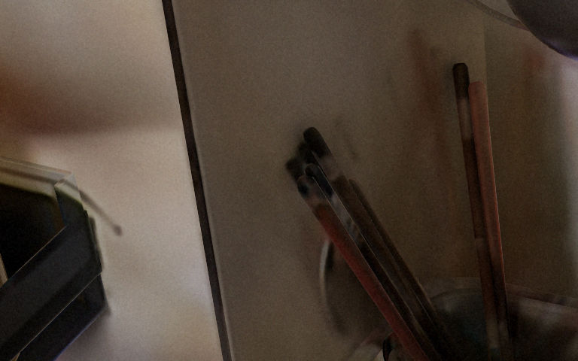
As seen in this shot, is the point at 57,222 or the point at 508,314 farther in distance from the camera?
the point at 508,314

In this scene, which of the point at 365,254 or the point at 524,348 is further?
the point at 524,348

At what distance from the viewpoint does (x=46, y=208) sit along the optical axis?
79.8 cm

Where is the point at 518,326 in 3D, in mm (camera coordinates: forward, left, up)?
(909, -114, -72)

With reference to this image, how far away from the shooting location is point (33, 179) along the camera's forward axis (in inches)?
31.14

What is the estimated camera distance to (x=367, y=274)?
79.2cm

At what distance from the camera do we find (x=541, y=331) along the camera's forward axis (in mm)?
903

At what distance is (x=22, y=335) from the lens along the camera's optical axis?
0.766 m

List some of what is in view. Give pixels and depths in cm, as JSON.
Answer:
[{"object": "chopstick", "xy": [317, 142], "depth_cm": 80.1}]

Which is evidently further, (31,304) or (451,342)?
(451,342)

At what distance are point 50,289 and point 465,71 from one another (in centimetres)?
25.5

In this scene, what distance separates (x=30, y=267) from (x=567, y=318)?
277mm

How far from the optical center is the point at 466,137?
2.989 feet

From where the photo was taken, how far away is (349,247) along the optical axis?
774 millimetres

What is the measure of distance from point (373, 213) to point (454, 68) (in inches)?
4.16

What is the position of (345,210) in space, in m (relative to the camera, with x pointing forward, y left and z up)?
(0.783, -0.024, -0.013)

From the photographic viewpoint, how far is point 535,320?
2.957ft

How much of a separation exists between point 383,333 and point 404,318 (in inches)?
2.20
